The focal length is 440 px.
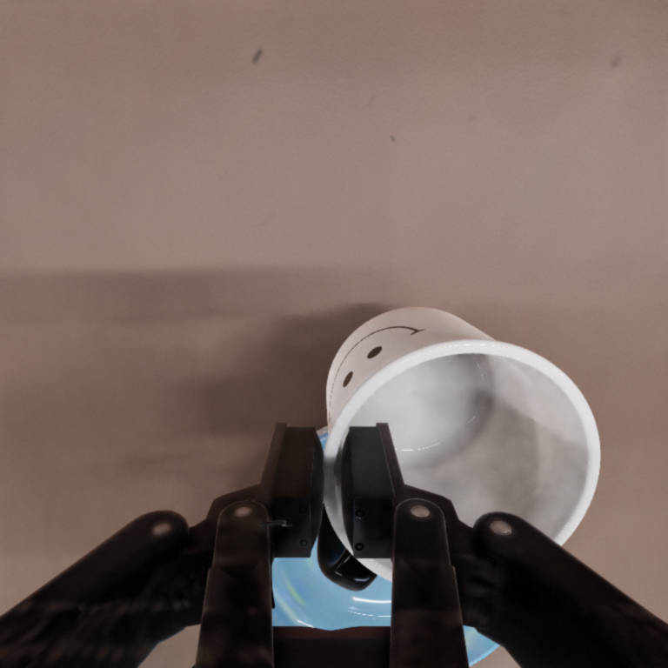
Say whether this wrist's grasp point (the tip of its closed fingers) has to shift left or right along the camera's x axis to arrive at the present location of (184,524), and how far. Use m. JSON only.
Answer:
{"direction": "left", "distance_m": 0.035}

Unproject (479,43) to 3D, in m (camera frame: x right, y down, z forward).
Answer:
(0.080, -0.158, 0.242)

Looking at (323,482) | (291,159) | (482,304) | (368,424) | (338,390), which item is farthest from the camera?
(482,304)

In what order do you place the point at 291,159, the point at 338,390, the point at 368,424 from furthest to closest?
the point at 291,159
the point at 368,424
the point at 338,390

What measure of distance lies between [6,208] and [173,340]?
0.389 feet

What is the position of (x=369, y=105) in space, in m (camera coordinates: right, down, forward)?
(0.020, -0.128, 0.247)

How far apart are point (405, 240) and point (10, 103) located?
232 mm

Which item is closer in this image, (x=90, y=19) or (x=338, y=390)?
(x=338, y=390)

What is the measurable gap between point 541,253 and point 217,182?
0.649 feet

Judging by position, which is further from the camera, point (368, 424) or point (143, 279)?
point (143, 279)

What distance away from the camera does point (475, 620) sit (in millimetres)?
104

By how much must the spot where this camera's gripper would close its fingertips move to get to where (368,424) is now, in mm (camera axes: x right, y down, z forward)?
(18, 3, 64)

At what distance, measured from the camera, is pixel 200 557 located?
3.98 inches

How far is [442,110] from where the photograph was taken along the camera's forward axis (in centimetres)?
24.9

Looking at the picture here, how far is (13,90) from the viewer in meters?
0.24

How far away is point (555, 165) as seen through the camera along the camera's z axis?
25.8 cm

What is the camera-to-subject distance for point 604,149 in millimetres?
257

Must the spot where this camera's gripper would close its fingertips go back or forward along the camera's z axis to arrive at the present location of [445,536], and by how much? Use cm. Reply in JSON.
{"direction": "back", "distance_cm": 6.6}

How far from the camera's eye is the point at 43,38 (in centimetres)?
23.5

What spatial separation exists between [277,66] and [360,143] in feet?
0.20

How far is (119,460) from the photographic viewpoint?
0.964ft

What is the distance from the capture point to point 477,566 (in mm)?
100

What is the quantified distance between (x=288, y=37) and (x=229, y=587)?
0.849 feet

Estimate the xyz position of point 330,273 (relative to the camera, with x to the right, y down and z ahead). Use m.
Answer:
(-0.002, -0.037, 0.269)

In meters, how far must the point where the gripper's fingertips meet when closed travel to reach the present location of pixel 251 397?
0.13

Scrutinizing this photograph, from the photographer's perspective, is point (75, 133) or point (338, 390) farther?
point (75, 133)

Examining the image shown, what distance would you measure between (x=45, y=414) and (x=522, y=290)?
1.027 feet
